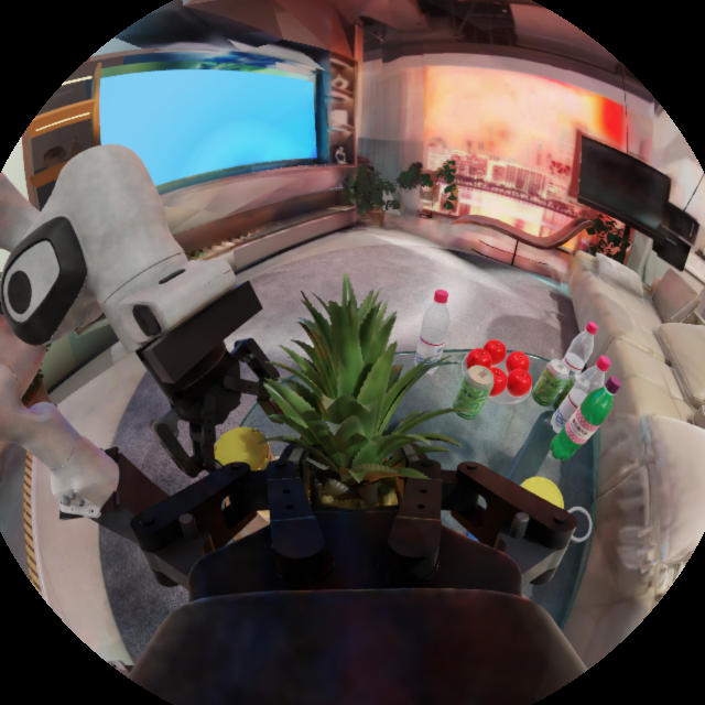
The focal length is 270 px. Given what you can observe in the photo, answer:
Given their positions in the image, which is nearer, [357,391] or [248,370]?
[357,391]

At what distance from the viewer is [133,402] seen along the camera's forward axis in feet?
3.452

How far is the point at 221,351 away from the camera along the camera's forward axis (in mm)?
214

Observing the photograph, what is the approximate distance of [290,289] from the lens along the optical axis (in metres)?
1.929

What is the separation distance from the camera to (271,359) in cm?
131.4

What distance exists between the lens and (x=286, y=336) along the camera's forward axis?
1.465 metres

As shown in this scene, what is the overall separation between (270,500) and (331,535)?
21mm

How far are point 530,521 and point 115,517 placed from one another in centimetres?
75.2

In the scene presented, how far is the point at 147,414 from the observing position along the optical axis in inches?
39.51

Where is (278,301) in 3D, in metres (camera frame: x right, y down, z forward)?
(-0.506, -0.348, 1.786)

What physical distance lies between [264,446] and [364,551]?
26.2 centimetres

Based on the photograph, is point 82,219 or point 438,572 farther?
point 82,219

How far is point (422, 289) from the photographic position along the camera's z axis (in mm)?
1923

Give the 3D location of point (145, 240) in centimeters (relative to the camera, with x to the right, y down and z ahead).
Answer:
(-15.0, -8.1, 14.7)

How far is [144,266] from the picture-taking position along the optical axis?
0.146 m

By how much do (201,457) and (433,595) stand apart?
249 mm

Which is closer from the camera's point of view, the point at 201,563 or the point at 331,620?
the point at 331,620
